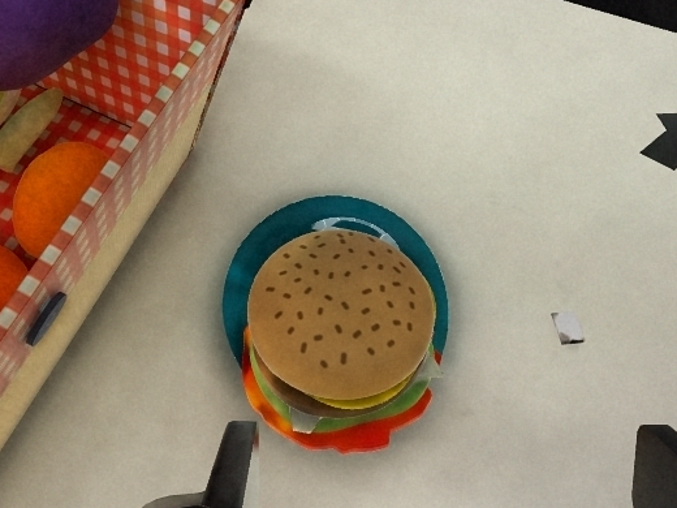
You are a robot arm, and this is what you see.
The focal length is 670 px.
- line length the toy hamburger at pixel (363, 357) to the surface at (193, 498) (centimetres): 10
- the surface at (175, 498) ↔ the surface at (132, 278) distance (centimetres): 19
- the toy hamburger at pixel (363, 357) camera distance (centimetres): 22
